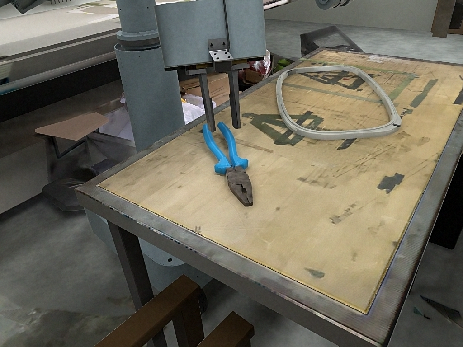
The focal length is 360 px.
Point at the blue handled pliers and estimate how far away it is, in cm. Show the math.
Position in the image: (240, 176)
Edges: (216, 172), (240, 157)
Size in pixels = √((240 − 216)² + (172 − 157)²) = 28 px
Real size ≈ 4.3 cm
Depth = focal length × real size ÷ size in pixels = 360 × 4.3 ÷ 28 = 55.3 cm
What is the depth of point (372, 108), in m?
0.70
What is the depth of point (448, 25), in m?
0.80
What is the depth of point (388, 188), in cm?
49.0
